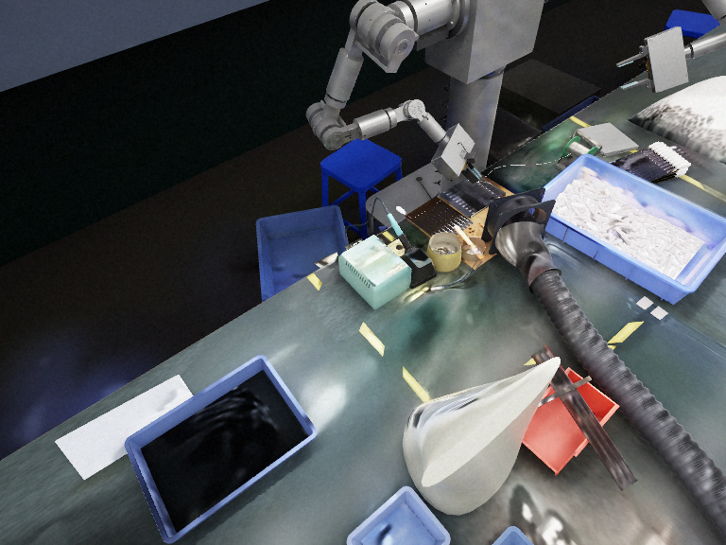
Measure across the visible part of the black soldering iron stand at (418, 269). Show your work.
Real size: about 10.2 cm
Edges: (408, 249), (425, 282)
Apparent size = sqrt((425 - 408)^2 + (282 - 249)^2) = 37 px
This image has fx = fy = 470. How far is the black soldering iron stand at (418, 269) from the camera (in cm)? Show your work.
Depth = focal length * real size / apparent size = 470 * 10.2 / 37 = 129.6 cm
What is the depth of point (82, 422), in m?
1.07
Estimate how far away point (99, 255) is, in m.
2.44
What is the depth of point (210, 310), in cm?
217.4
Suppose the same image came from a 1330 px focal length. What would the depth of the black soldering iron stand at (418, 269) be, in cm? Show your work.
Depth = focal length * real size / apparent size = 1330 * 10.2 / 37 = 366.6 cm
